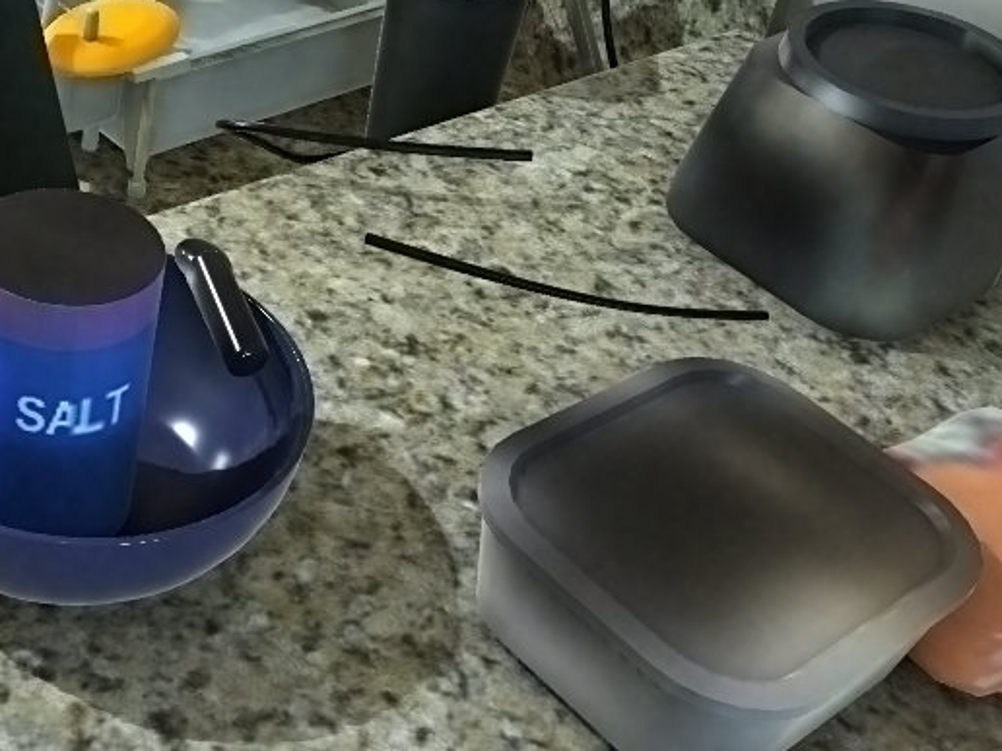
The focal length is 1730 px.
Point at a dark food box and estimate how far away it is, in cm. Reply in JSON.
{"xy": [649, 616], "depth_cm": 58.5}
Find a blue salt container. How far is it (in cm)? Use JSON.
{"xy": [57, 315], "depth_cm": 58.2}
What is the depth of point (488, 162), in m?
0.95
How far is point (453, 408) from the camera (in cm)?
76.4
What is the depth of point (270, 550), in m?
0.67
